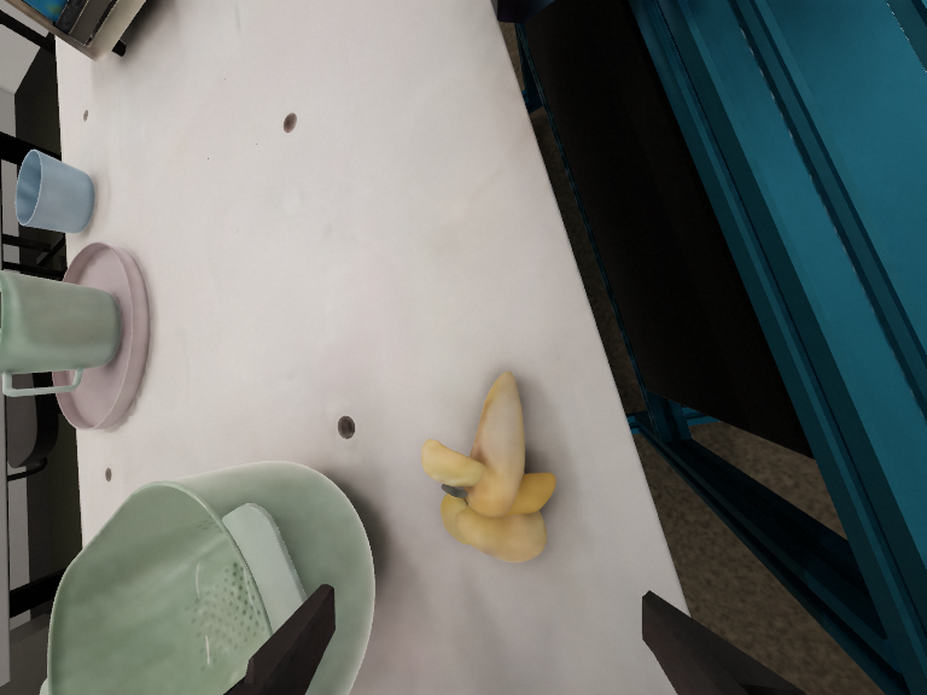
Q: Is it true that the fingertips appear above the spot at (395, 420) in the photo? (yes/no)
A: no
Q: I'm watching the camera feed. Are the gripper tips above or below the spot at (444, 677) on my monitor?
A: above
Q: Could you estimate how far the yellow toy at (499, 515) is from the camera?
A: 14 cm
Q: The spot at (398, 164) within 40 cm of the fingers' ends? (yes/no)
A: yes
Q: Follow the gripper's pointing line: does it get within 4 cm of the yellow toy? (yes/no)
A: yes
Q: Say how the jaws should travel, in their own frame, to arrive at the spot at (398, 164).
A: left 6 cm, up 23 cm, forward 11 cm
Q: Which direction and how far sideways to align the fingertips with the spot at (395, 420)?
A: left 6 cm
